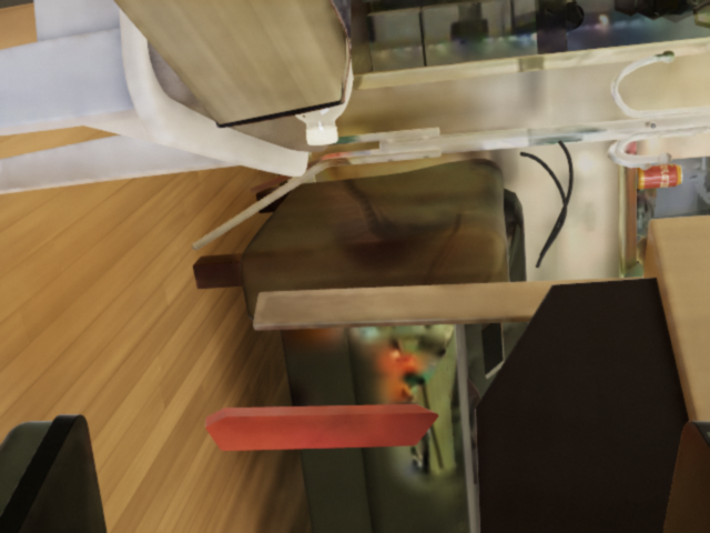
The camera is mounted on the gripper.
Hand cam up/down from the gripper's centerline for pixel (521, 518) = down
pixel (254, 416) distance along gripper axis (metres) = 0.199
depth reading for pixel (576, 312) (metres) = 0.267
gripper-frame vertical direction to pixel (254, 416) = down
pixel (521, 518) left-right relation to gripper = right
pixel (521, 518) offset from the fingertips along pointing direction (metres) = 0.099
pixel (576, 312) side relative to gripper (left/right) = right
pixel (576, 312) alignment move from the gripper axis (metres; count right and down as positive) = [0.068, 0.062]
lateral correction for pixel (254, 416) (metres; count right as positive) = -0.044
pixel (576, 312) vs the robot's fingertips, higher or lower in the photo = higher
